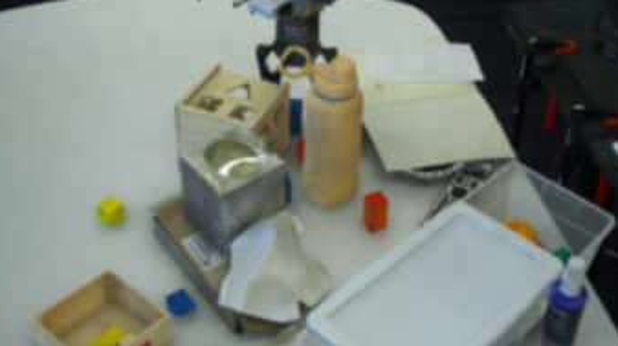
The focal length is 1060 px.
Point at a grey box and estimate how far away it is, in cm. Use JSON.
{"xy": [235, 162], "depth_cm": 153.5}
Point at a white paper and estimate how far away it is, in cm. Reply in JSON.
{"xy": [424, 59], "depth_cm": 204.3}
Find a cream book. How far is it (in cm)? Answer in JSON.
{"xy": [389, 119], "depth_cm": 187.2}
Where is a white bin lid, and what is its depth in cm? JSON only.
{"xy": [411, 332], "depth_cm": 138.3}
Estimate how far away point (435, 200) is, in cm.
177.5
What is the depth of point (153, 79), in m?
1.993
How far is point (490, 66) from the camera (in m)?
3.454
